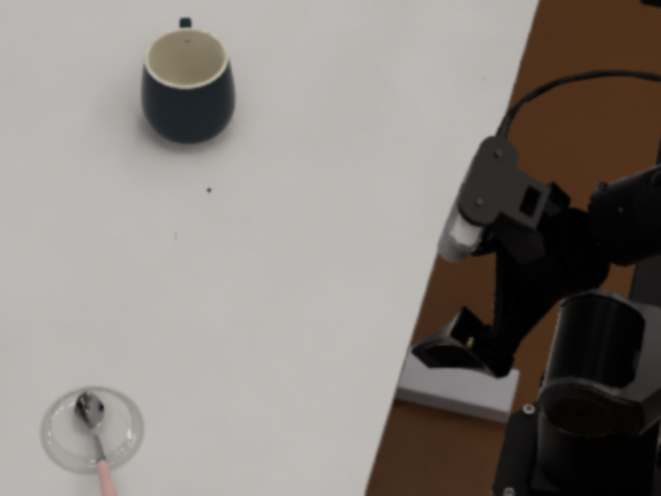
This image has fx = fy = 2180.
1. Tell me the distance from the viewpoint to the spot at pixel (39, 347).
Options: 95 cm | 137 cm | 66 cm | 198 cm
198 cm
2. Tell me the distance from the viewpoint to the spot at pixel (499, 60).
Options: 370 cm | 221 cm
221 cm
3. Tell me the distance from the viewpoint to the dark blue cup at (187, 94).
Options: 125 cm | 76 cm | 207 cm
207 cm
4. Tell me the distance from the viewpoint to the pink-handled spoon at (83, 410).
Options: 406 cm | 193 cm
193 cm
